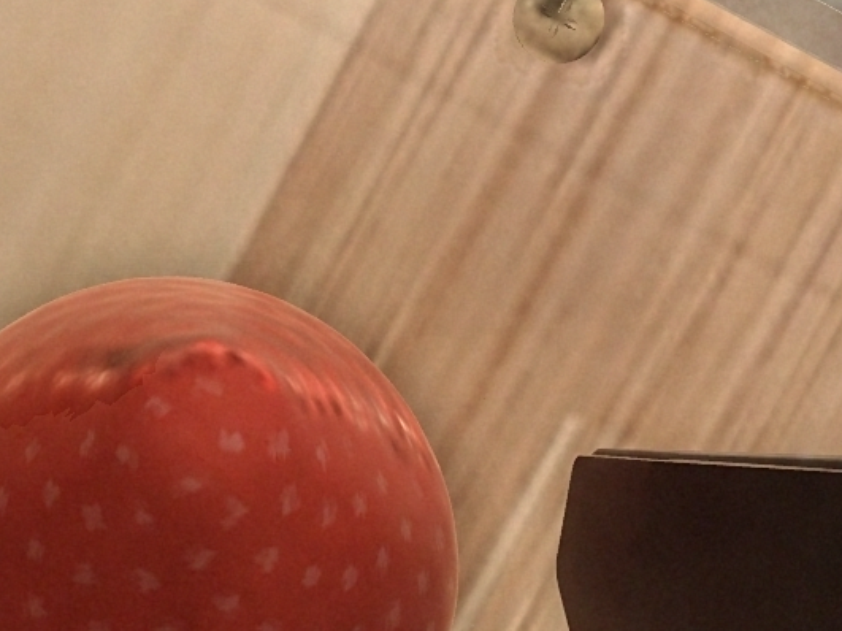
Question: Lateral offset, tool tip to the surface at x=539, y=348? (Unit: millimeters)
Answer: Just about 32 millimeters to the right.

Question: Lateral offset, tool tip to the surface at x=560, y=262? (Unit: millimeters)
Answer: Just about 33 millimeters to the right.

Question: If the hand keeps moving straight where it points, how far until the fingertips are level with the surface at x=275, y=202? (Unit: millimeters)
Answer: 30 millimeters forward.

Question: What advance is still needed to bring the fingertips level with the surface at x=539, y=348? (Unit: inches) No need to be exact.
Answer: 1 inch more.

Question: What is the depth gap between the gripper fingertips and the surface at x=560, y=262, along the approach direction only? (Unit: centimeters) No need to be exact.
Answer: Roughly 3 centimeters.

